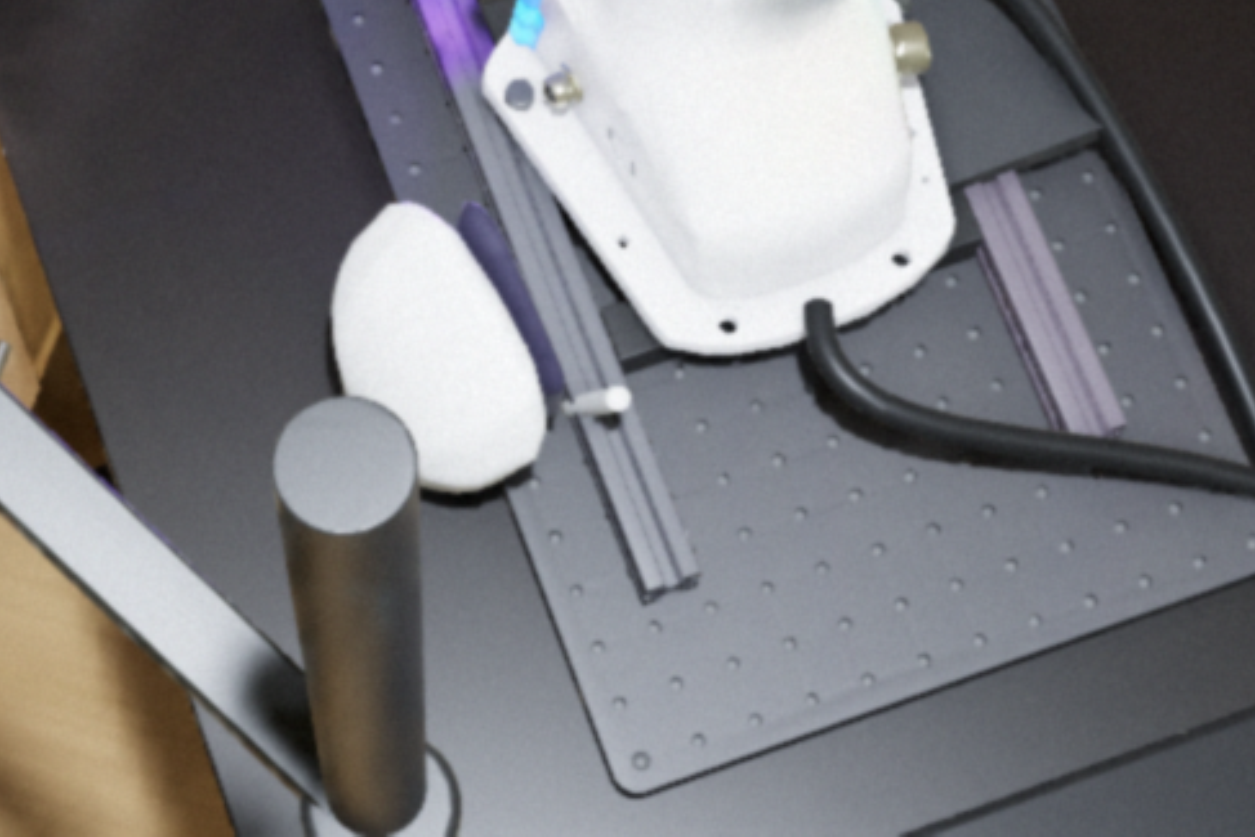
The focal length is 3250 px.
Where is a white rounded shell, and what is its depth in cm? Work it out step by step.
Location: (447, 310)
Endpoints: (361, 232), (535, 456)
Span in the image = sqrt((535 - 361)^2 + (456 - 232)^2) = 284 px
Real span: about 11.4 cm
Distance = focal length * real span / span in the image = 3250 * 11.4 / 284 = 130.5 cm
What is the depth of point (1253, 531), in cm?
138.5
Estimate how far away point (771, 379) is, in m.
1.401
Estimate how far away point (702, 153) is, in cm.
130.8
